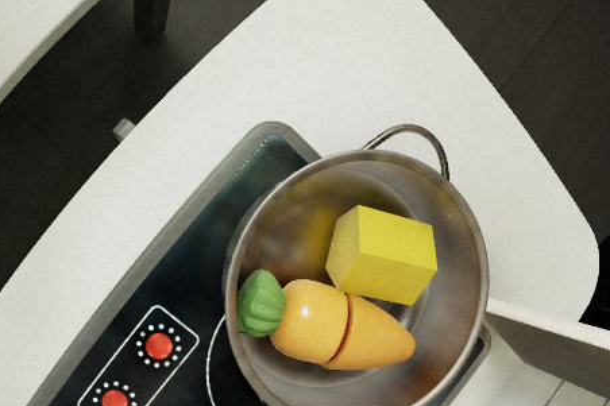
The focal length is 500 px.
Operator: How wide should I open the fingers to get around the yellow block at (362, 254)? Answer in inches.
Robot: Approximately 2.1 in.
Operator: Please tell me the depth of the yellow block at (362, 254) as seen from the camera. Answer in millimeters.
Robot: The depth is 216 mm.
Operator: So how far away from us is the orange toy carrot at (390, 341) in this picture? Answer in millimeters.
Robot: I'd say 232 mm.
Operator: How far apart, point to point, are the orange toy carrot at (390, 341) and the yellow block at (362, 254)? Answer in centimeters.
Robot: approx 4.6 cm
